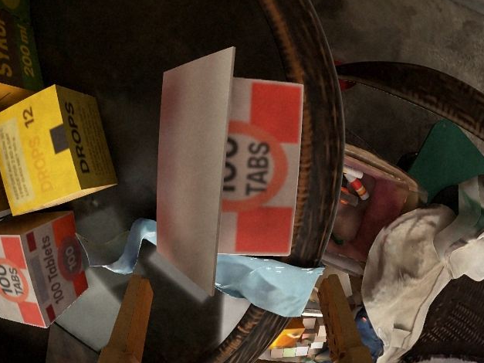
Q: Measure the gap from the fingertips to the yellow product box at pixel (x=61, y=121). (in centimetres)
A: 17.9
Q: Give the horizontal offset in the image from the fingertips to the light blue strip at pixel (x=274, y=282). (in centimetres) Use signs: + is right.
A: +4.1
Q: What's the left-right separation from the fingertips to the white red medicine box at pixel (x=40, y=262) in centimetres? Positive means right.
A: -16.7
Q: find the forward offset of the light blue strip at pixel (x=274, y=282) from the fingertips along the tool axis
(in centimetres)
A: 9.4
